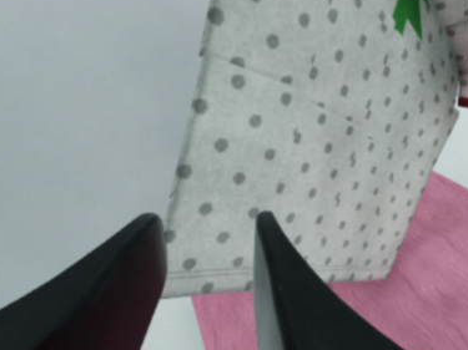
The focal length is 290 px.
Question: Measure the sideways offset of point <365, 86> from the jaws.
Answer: Right: 0.10 m

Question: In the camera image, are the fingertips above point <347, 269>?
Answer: Yes

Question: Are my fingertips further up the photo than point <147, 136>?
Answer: No

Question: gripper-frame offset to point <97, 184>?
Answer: Left: 0.23 m, down: 0.15 m and forward: 0.32 m

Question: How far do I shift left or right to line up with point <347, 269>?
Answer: Right: 0.11 m

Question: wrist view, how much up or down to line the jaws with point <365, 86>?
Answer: Up: 0.02 m

